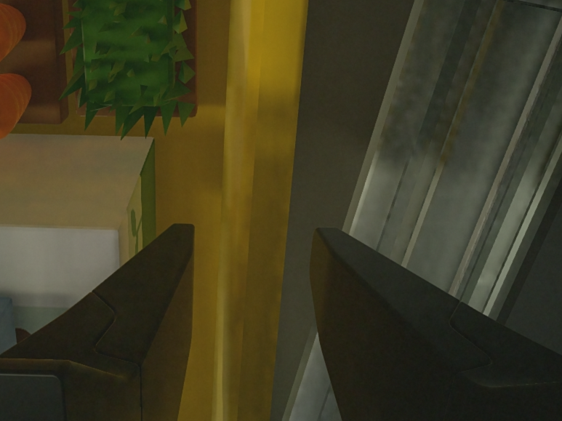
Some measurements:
To line up with the toy turf, the gripper must shift left.
Measured sideways from the fingers, the position of the toy carrots is 52 mm left.
To touch the spot at pixel (510, 296), the robot must shift its gripper 84 mm right, 47 mm down and 56 mm forward.
The along-axis distance from the fingertips to the toy turf works out to 32 mm.
